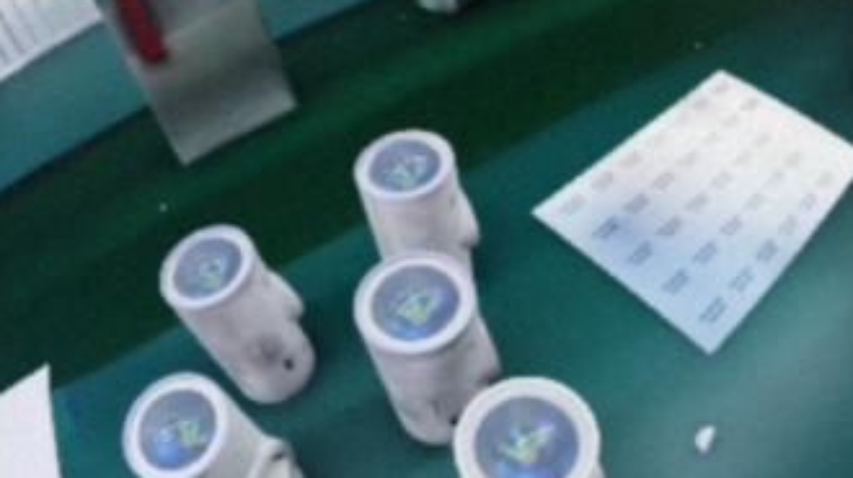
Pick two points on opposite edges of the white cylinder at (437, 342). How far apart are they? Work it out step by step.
True size: about 4.6 cm
Endpoints: (377, 370), (482, 323)
Size in the image = sqrt((482 - 377)^2 + (370 - 323)^2) = 115 px
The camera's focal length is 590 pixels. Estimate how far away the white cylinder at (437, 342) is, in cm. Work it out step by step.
Distance from the camera = focal length * true size / size in the image = 590 * 4.6 / 115 = 23.6 cm
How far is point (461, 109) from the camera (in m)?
0.452
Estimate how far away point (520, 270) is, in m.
0.343
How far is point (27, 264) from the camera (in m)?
0.449
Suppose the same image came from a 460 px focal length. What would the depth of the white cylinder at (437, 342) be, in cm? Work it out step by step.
Distance from the camera = focal length * true size / size in the image = 460 * 4.6 / 115 = 18.4 cm
